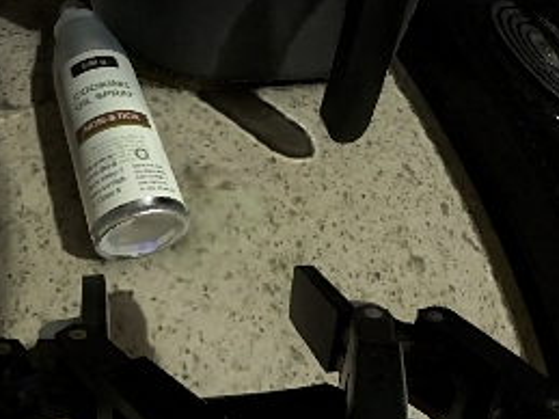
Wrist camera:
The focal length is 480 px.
Which one is deeper in the image, the spot at (311, 206) or the white oil spray can at (108, 134)?
The spot at (311, 206)

I'm trying to figure out if the spot at (152, 307) or the spot at (14, 368) is closer to the camera. Which?
The spot at (14, 368)

Depth of the spot at (72, 247) from the viewer? A rough figure will do.
Approx. 0.26 m

Say the depth of the spot at (249, 195). A rough figure will do.
Approx. 0.31 m

camera to the spot at (212, 26) distance pls
A rough figure will do.
Approx. 0.29 m

